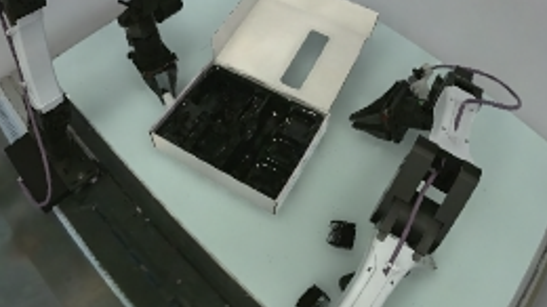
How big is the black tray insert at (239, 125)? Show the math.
Actual size ≈ 25.6 cm
Edges: (185, 95), (300, 159)
Size in the image = √((300 - 185)² + (159 - 95)²) = 132 px
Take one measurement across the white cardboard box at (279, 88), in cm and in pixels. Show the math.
Actual size ≈ 27.6 cm
Edges: (212, 49), (330, 117)
Size in the image = √((330 - 212)² + (117 - 49)²) = 136 px
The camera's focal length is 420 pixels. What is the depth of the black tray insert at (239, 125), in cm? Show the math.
Depth = focal length · actual size / size in the image = 420 · 25.6 / 132 = 81.5 cm
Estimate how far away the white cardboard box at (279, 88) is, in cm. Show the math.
Depth = focal length · actual size / size in the image = 420 · 27.6 / 136 = 85.2 cm
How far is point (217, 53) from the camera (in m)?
0.872
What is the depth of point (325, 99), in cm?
79.4
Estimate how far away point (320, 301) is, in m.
0.620
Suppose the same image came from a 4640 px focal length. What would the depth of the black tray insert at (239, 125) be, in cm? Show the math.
Depth = focal length · actual size / size in the image = 4640 · 25.6 / 132 = 899.9 cm
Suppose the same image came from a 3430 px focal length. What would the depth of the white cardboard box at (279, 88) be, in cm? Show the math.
Depth = focal length · actual size / size in the image = 3430 · 27.6 / 136 = 696.1 cm
